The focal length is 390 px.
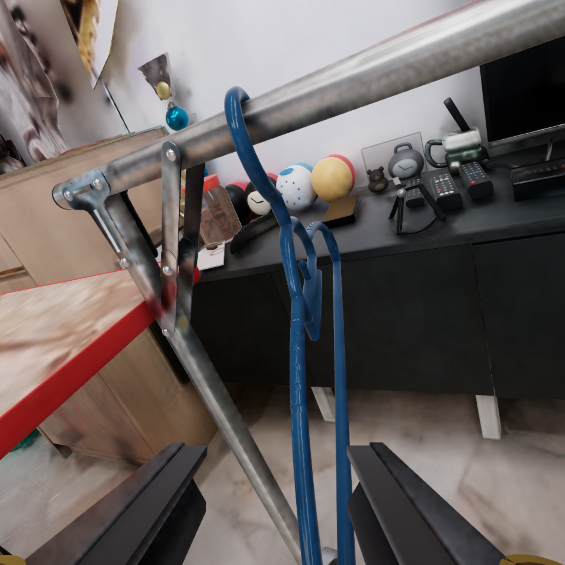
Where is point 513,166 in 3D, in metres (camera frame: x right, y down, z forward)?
(0.439, -0.221, 0.738)

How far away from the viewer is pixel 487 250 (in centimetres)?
60.3

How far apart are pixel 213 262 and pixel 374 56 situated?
772 mm

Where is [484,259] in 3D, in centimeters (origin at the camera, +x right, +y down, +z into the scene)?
(31.9, -3.6, 61.2)

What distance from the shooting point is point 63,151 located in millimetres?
1098

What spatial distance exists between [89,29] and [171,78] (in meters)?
0.228

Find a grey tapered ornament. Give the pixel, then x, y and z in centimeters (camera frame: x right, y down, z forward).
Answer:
[157, 77], at (-35.4, -58.1, 111.9)

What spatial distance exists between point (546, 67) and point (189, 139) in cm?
73.3

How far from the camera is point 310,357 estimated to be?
89.1 cm

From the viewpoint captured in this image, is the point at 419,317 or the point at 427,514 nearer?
the point at 427,514

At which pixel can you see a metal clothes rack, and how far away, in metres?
(191, 153), 0.229 metres

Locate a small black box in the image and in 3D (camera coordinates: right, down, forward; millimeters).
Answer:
(534, 176), at (413, -174, 635)

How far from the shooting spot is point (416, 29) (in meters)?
0.151

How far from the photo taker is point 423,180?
0.945 meters

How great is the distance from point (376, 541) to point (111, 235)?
0.281m

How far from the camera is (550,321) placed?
0.618m

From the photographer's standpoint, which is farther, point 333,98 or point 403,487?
point 333,98

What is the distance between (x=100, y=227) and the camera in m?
0.309

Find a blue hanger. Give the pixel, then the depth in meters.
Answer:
(305, 503), 0.138 meters

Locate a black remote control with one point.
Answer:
(444, 196)

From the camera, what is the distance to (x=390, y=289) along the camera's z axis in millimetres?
711

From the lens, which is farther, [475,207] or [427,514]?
[475,207]
